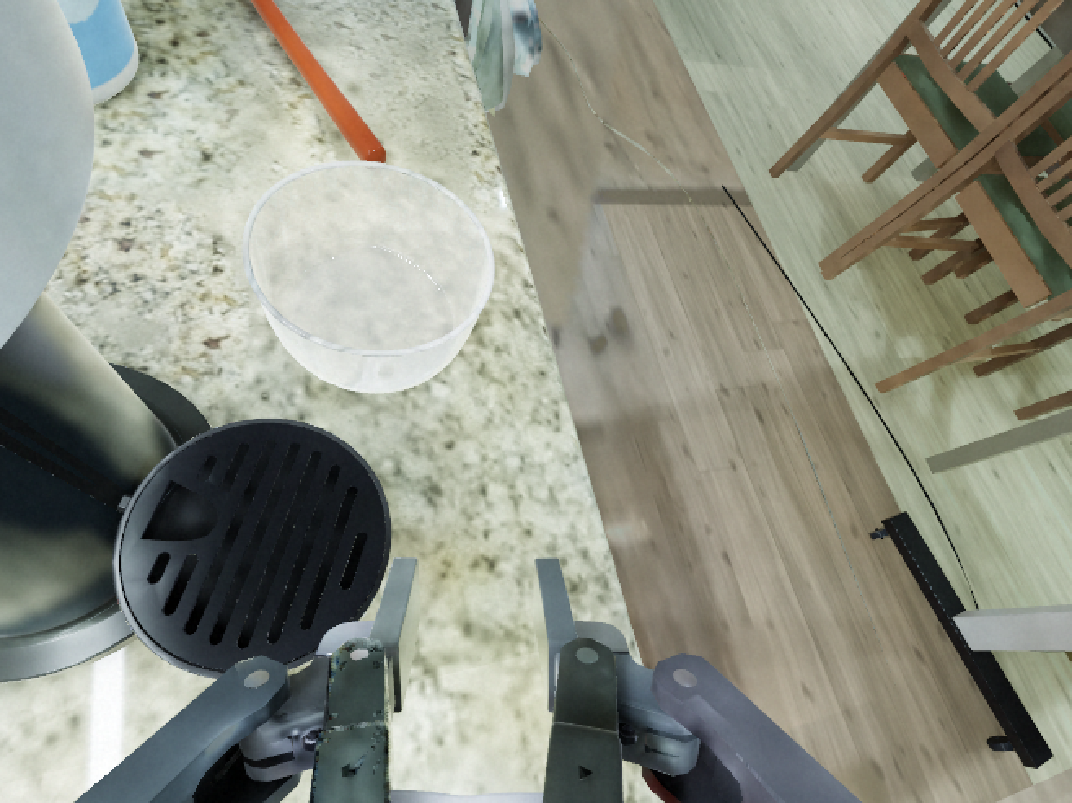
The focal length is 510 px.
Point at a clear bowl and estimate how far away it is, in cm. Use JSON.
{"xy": [370, 272], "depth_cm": 31.2}
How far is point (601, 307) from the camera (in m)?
1.497
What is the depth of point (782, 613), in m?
1.258
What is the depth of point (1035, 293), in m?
1.280
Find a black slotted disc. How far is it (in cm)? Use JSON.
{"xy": [233, 510], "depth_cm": 17.8}
